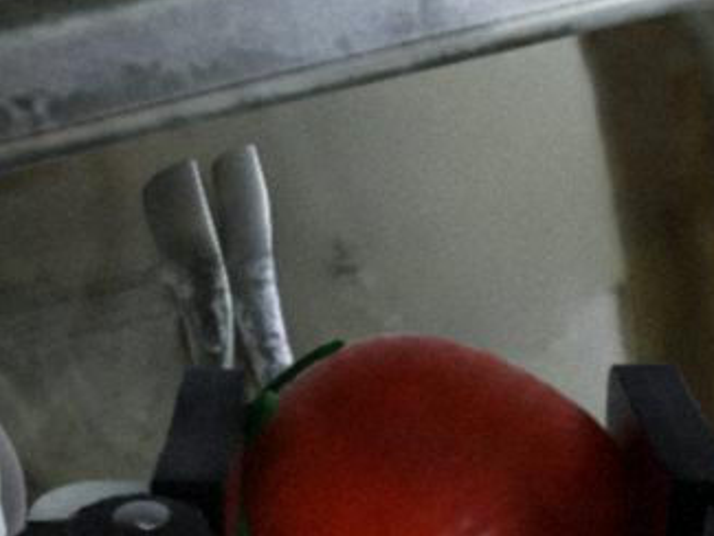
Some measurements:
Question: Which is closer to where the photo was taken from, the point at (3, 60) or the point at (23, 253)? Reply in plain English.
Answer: The nearer one is the point at (3, 60).

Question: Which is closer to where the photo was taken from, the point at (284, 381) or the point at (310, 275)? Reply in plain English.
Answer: The nearer one is the point at (284, 381).

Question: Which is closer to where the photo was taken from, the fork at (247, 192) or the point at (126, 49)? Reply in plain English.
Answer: The nearer one is the point at (126, 49).

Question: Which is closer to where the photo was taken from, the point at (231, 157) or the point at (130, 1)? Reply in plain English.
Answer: The nearer one is the point at (130, 1).

